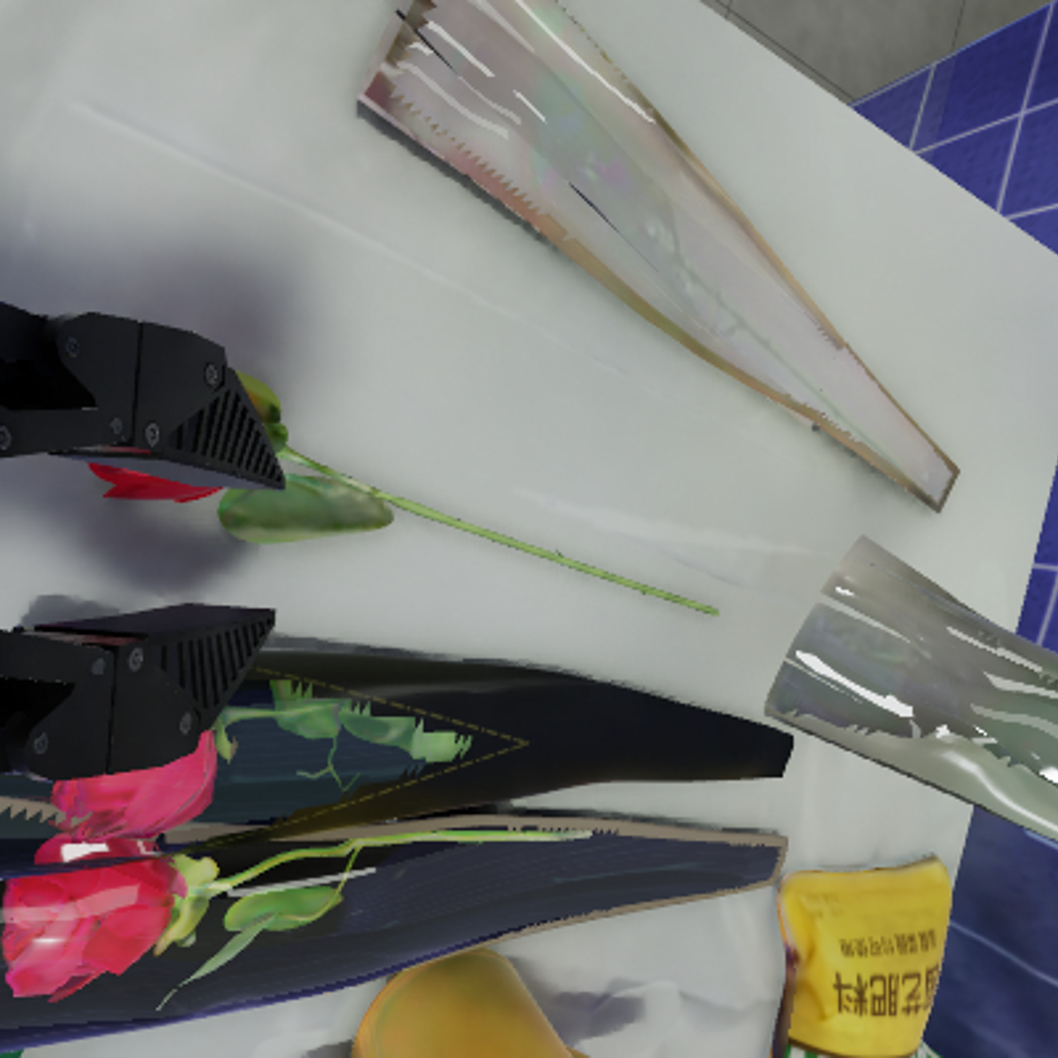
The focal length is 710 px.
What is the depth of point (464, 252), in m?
0.329
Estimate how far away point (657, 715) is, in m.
0.386
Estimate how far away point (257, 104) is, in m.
0.287
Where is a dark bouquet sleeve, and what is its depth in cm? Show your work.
Position in the image: (390, 897)
Edges: (325, 830), (348, 989)
Size in pixels = √((348 - 325)² + (989 - 830)²) = 161 px
True size ≈ 6.9 cm
Depth = focal length · true size / size in pixels = 710 · 6.9 / 161 = 30.4 cm
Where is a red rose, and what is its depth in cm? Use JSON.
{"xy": [358, 514], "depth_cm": 30.5}
